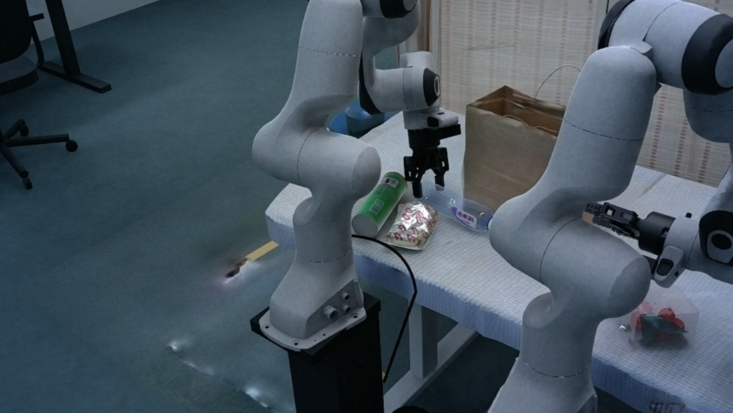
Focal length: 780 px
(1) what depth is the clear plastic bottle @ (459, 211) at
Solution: Looks like 1.81m.
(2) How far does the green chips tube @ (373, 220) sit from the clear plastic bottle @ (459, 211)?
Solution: Around 0.20m.
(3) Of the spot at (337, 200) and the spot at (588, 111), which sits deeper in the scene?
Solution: I think the spot at (337, 200).
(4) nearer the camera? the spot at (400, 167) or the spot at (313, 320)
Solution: the spot at (313, 320)
